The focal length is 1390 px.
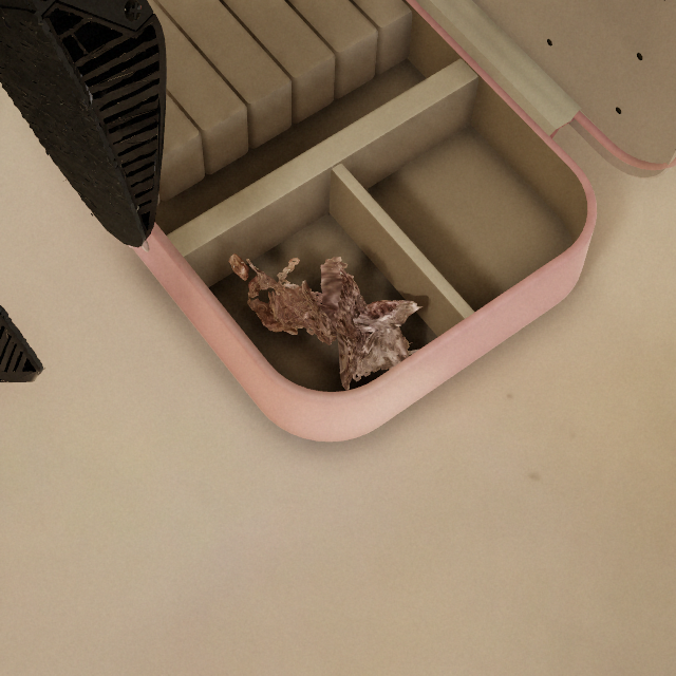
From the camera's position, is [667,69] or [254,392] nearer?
[667,69]

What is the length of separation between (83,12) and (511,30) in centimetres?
15.3

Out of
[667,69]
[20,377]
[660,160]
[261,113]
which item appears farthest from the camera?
[261,113]

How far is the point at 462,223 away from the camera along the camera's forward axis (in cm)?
40.9

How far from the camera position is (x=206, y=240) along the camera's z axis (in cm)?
37.5

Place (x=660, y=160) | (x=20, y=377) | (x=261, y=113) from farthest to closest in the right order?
(x=261, y=113) → (x=660, y=160) → (x=20, y=377)

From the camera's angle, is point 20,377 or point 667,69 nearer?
point 20,377

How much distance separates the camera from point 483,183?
41.6cm

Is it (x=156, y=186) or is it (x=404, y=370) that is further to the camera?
(x=404, y=370)

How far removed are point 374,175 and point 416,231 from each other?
2.1 cm

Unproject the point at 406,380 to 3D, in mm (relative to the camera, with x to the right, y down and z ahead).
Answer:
(18, 11, 364)

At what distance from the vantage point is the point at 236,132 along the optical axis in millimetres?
404

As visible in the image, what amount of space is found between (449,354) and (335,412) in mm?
36

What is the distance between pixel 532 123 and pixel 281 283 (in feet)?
0.279

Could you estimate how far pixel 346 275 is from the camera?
14.59 inches

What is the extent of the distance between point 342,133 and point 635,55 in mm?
85

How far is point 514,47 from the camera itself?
0.398 meters

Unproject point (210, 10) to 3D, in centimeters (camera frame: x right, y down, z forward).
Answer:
(-3.8, -9.8, 41.3)

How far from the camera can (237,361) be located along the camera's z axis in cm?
37.2

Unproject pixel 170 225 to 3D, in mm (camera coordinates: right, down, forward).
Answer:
(-49, -33, 406)

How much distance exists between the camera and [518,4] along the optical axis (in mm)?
387

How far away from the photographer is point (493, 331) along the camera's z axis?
1.244ft

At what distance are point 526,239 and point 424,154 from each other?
41 millimetres
